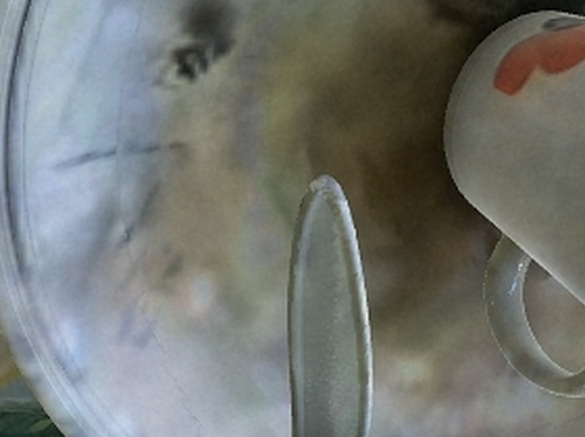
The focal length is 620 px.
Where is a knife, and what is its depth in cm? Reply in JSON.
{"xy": [336, 292], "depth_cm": 9.6}
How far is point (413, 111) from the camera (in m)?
0.207
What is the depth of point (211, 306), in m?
0.198
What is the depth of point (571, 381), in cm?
16.4
